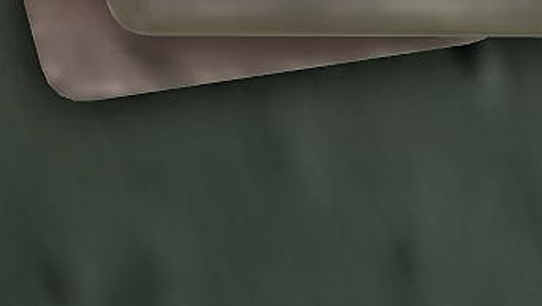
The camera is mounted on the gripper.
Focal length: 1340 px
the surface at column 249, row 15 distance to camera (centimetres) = 20.3
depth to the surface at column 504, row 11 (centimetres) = 20.5
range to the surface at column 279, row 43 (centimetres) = 21.9
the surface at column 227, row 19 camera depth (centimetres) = 20.3
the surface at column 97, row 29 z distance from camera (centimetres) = 21.7
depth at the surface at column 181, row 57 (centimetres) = 21.9
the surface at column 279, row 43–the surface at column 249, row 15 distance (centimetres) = 1.7
